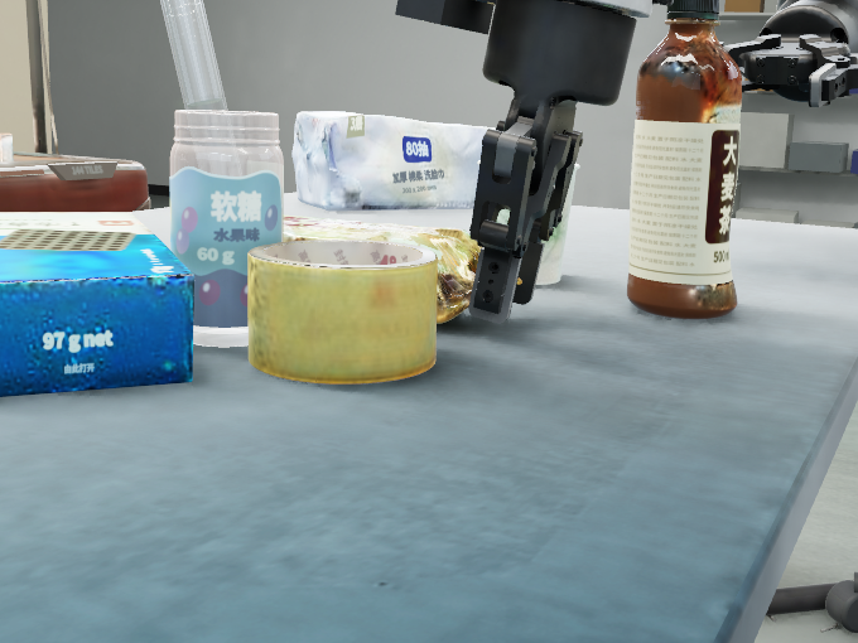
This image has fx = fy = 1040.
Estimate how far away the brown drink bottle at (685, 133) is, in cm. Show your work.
Physical span ≈ 17.8 cm
Opposite edges: (682, 318), (687, 18)
Span in the image = √((687 - 682)² + (318 - 18)²) = 300 px
Distance = focal length × physical span / span in the image = 1040 × 17.8 / 300 = 61.7 cm
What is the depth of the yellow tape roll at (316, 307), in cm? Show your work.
Physical span ≈ 8.8 cm
Opposite edges: (247, 312), (436, 312)
Span in the image = 436 - 247 = 189 px
Distance = focal length × physical span / span in the image = 1040 × 8.8 / 189 = 48.4 cm
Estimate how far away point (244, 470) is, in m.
0.36
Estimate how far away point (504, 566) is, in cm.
29.3
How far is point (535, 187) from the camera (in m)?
0.55
